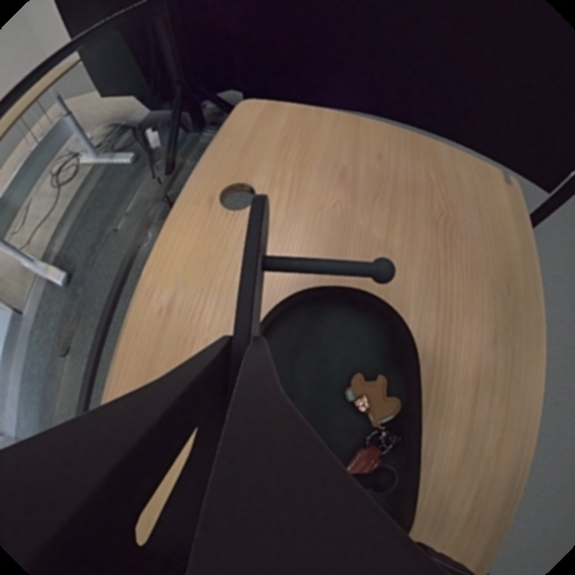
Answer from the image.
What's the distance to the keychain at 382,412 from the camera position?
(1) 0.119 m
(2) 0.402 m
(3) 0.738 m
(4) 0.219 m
4
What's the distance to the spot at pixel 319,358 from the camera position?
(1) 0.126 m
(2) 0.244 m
2
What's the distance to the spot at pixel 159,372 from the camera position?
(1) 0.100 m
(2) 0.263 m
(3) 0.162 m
2
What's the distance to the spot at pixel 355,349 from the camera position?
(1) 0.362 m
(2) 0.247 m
2
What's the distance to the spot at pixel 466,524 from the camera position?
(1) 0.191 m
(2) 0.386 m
1
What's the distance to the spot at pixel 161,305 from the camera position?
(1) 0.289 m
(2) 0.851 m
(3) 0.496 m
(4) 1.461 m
1
